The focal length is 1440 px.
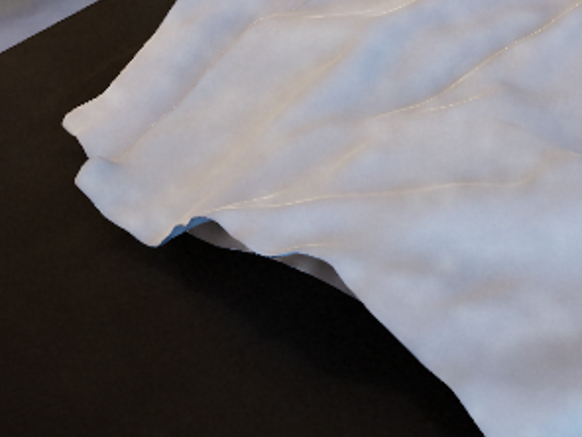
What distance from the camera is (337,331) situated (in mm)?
457

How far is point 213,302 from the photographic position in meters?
0.502

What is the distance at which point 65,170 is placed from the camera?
64.3 centimetres

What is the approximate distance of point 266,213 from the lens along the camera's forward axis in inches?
17.73

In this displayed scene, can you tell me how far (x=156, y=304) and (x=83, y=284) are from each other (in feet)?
0.153

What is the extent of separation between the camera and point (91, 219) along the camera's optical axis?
1.946ft

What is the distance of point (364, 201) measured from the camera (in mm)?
449

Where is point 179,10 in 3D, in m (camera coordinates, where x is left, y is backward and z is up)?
(0.051, -0.661, 0.094)

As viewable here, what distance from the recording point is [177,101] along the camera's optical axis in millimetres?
620

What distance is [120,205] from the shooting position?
0.552m

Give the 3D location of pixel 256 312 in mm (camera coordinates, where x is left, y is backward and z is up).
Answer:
(12, -486, -32)

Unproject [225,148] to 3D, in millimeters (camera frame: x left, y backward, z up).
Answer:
(25, -555, 27)

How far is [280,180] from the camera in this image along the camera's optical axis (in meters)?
0.501
